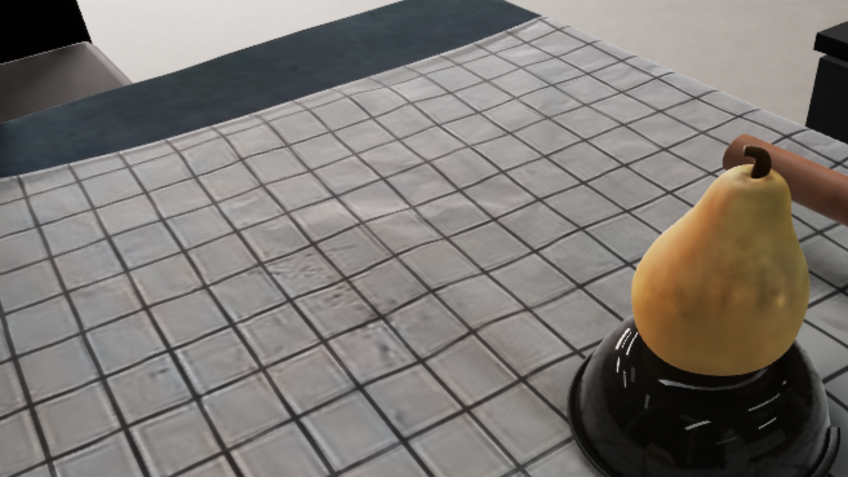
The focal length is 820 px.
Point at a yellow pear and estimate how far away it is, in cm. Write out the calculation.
Location: (737, 242)
Edges: (660, 358), (792, 221)
Size in pixels = √((792 - 660)² + (358 - 221)²) = 190 px
True size ≈ 8.0 cm
Distance from the camera = focal length × true size / size in pixels = 820 × 8.0 / 190 = 34.5 cm
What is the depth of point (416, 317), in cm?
48.8
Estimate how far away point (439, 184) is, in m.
0.603
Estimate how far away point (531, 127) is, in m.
0.660
